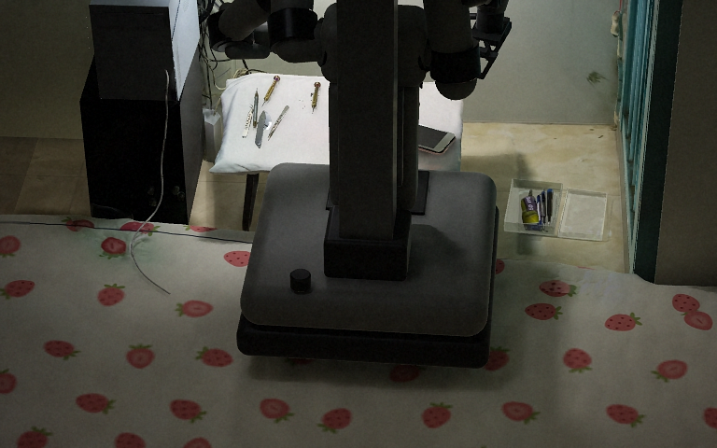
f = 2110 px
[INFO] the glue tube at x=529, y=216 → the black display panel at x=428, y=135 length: 1 foot
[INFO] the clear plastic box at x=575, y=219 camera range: 15 feet
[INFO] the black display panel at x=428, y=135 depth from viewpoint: 15 feet
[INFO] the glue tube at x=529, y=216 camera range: 15 feet
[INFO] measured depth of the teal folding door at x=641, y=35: 15 feet
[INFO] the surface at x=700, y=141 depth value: 14 feet
